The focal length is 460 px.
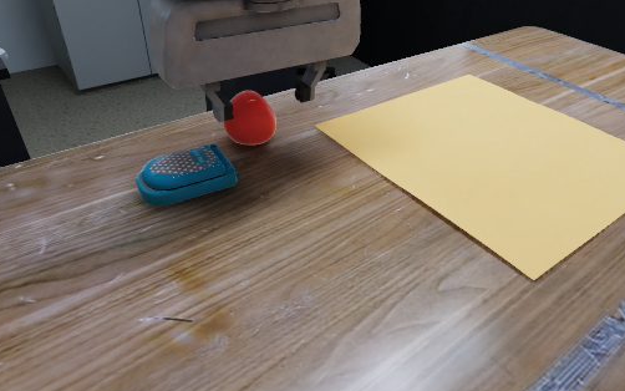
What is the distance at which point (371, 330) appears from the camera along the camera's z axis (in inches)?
13.01

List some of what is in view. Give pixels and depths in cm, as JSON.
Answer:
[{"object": "yellow rectangular sheet", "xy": [499, 146], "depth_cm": 54.3}, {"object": "blue rounded box", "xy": [194, 178], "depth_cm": 43.1}, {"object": "red rounded fruit", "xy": [253, 126], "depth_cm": 49.1}]

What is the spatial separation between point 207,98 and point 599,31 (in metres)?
1.703

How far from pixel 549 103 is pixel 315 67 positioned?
37.2 cm

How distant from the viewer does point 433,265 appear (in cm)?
38.5

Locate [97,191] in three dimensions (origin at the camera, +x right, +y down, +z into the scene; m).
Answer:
(-0.208, -0.004, 0.445)

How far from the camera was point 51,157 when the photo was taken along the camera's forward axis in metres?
0.488

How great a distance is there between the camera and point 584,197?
0.469 m

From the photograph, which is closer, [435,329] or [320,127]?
[435,329]

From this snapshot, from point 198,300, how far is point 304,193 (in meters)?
0.159

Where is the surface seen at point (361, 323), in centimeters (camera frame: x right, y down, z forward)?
(3.6, 9.4, 33.5)

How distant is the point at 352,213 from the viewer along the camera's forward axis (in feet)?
1.429

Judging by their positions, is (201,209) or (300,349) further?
(201,209)

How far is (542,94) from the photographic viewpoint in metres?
0.671

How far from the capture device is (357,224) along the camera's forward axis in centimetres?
42.3

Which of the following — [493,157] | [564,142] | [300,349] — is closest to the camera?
[300,349]

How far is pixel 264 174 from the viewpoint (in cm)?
47.9

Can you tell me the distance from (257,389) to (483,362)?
0.155 m
